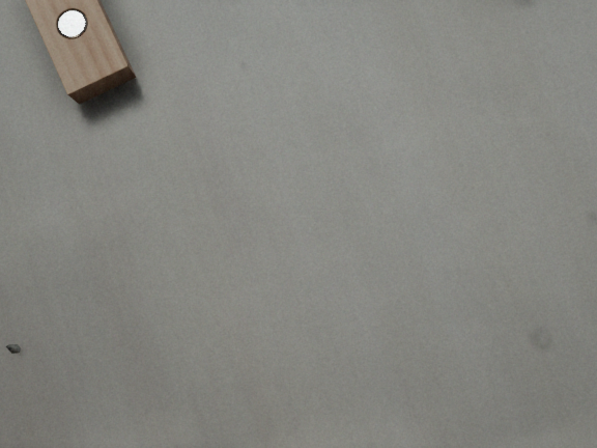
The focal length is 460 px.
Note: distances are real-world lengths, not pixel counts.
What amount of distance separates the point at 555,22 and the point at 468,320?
8.4cm

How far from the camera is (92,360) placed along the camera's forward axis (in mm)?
116

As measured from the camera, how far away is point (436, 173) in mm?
125

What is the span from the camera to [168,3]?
0.126 metres

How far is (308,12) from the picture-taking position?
0.419 feet

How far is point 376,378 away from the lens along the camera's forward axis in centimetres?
11.9

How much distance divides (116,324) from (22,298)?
2.6 cm

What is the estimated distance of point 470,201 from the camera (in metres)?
0.125

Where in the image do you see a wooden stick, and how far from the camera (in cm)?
(93, 66), 11.6 cm

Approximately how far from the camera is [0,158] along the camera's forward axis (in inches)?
4.70

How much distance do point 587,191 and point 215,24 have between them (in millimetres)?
109

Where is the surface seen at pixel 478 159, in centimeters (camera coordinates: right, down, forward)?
(4.7, -1.7, 12.6)

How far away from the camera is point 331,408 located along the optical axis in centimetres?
11.8

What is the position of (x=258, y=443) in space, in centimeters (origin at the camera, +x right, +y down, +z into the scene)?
(-1.0, 5.6, 11.6)

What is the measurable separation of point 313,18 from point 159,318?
0.300ft
